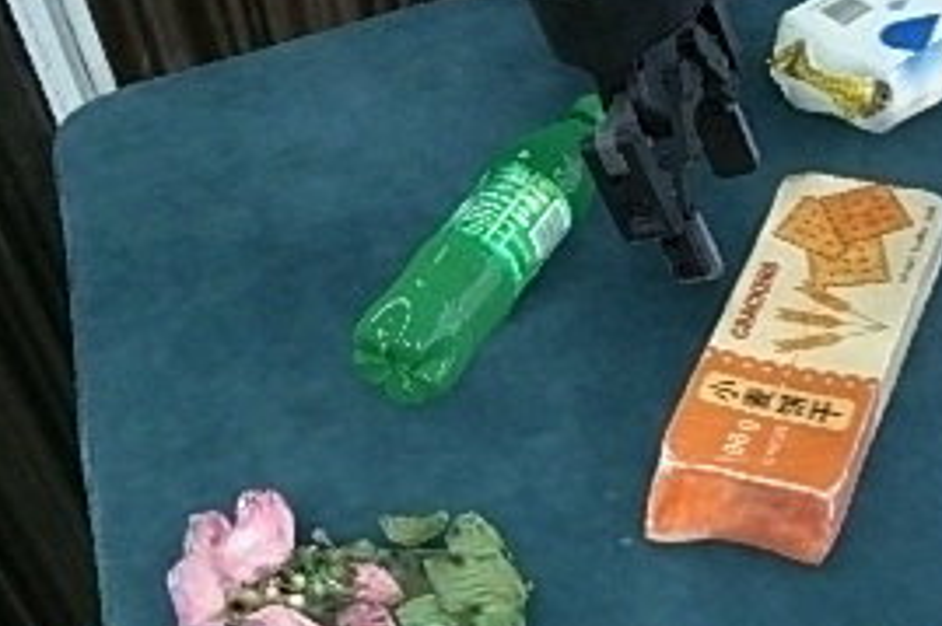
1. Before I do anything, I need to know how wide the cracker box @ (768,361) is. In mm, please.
~90 mm
